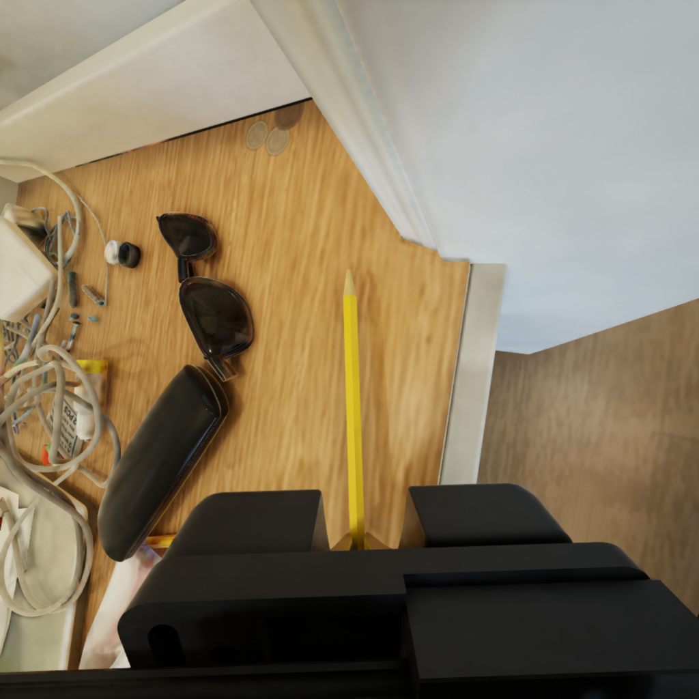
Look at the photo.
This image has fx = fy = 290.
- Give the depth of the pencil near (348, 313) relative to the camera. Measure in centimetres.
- 14.1cm
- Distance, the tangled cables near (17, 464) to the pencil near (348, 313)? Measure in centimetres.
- 25.4cm
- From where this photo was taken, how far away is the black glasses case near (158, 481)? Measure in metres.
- 0.193m
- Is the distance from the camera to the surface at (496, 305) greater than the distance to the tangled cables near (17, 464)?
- No
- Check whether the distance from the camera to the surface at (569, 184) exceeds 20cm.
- No
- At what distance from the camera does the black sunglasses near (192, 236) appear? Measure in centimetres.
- 21.8cm
